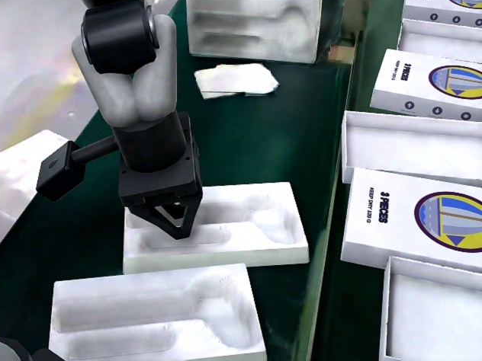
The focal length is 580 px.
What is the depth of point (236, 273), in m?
0.529
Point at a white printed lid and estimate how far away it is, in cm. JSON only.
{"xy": [409, 202], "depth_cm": 56.5}
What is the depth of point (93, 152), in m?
0.502
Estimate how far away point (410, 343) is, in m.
0.476
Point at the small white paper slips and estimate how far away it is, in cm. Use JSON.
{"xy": [200, 74], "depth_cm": 83.3}
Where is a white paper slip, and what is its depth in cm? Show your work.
Pixel: (228, 78)
Endpoints: (209, 78), (272, 79)
Apparent size = √((272 − 209)² + (79 − 78)²) = 63 px
Physical size ≈ 8.9 cm
Depth = focal length × physical size ÷ apparent size = 580 × 8.9 ÷ 63 = 81.9 cm
